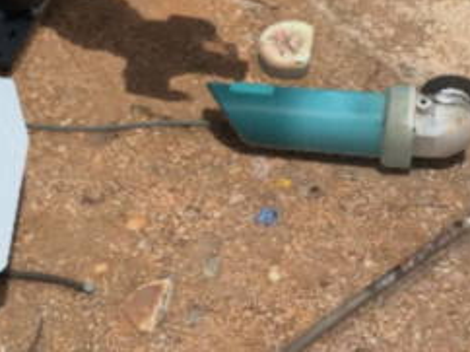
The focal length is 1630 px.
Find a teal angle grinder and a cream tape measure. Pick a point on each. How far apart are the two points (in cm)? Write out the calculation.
Teal angle grinder: at (424, 133), depth ≈ 174.9 cm
Cream tape measure: at (274, 59), depth ≈ 185.7 cm
Difference across the image ≈ 18.3 cm
Depth difference = 185.7 - 174.9 = 10.8 cm
Straight-line distance = √(difference across the image² + depth difference²) = √(18.3² + 10.8²) = 21.2 cm
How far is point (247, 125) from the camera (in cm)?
175.3
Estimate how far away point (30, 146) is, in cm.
177.0
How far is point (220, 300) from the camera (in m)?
1.64
